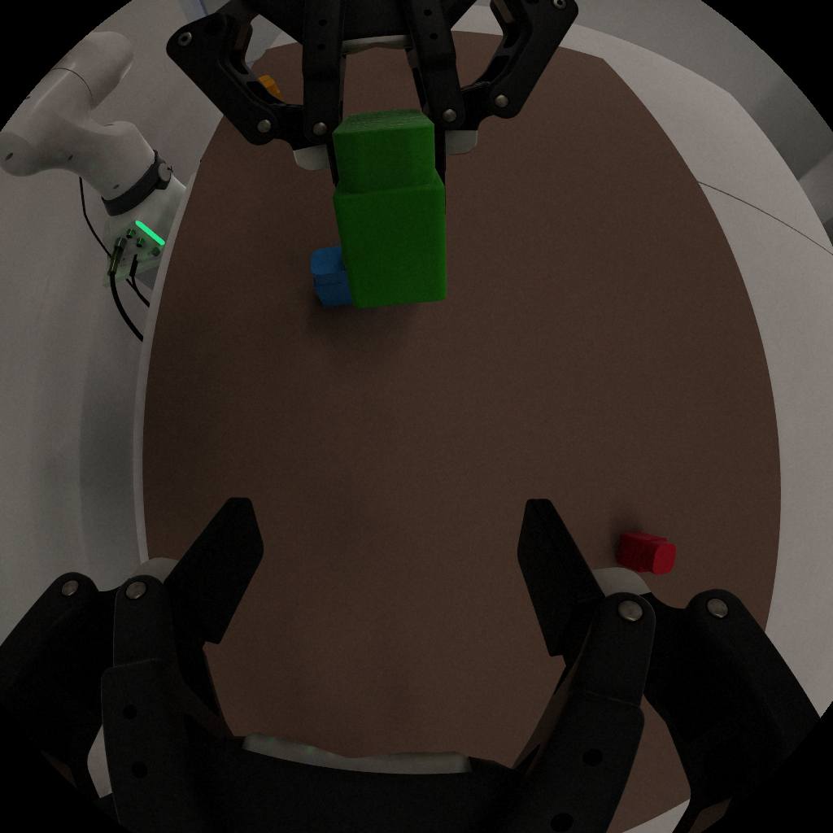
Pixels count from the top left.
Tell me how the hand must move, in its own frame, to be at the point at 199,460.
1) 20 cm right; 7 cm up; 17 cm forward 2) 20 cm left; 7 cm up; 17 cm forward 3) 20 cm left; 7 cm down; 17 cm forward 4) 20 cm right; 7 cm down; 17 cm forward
3) 20 cm left; 7 cm down; 17 cm forward

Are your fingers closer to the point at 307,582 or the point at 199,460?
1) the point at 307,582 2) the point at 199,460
1) the point at 307,582

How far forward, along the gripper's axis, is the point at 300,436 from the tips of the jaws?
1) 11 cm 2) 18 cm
2) 18 cm

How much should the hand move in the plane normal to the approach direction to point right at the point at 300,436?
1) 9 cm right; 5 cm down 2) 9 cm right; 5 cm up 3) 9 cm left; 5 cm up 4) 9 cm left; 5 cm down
4) 9 cm left; 5 cm down

